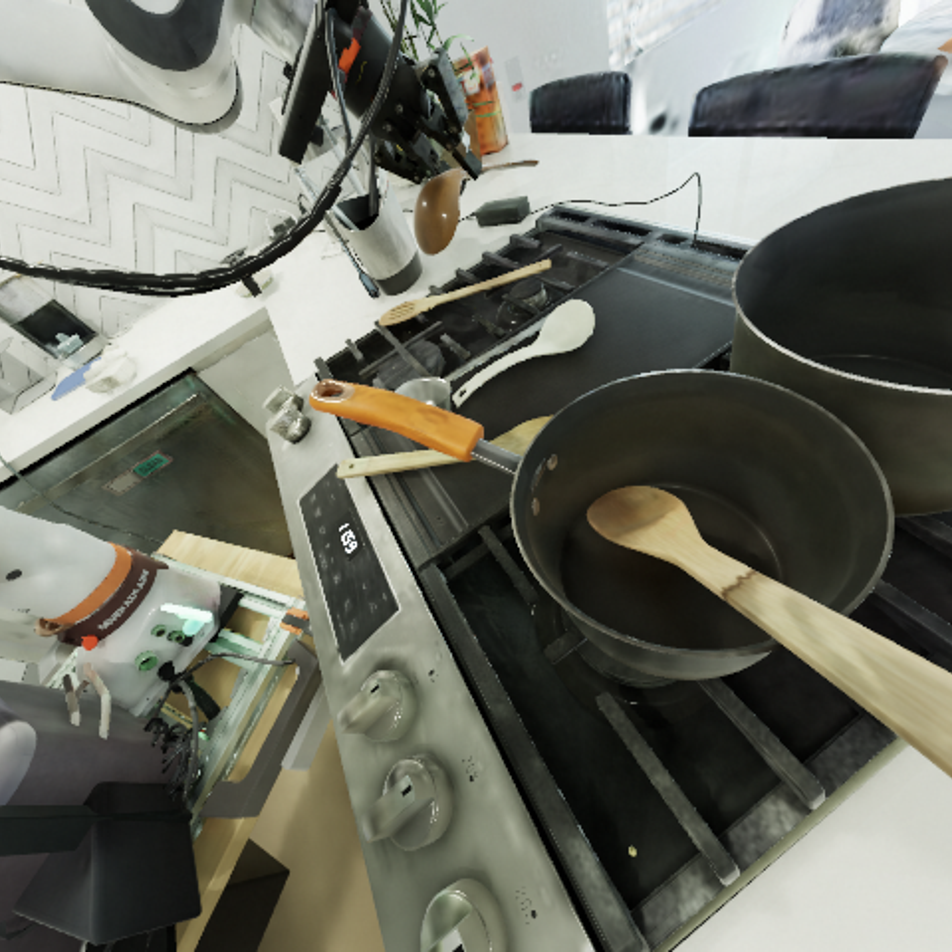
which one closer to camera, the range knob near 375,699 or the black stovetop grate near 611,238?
range knob
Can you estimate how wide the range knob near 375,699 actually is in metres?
0.054
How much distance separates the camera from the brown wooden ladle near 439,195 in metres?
0.417
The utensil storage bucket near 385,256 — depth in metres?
0.720
